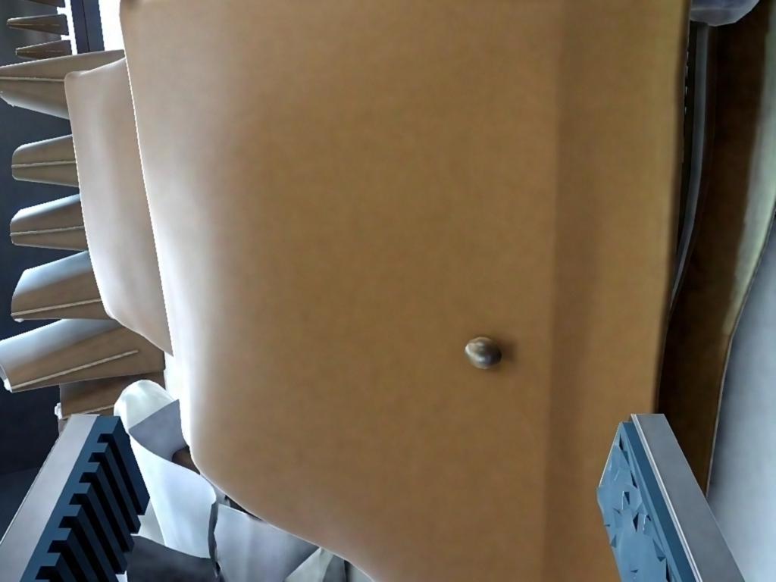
How far ahead of the fingertips, along the gripper's axis, is the point at (247, 480)?
=> Roughly 113 millimeters
What's the distance from the claw tips to the point at (491, 233)?
=> Roughly 86 millimeters
Does the hand's line of travel pass the point at (624, 412) at a distance of 49 millimeters or less? Answer yes or no.
=> No
What is the projected distance from the fingertips to the point at (624, 412) along the approach direction?
=> Roughly 43 millimeters
How far do I shift left or right to line up with the point at (247, 480)?
=> Left 64 millimeters
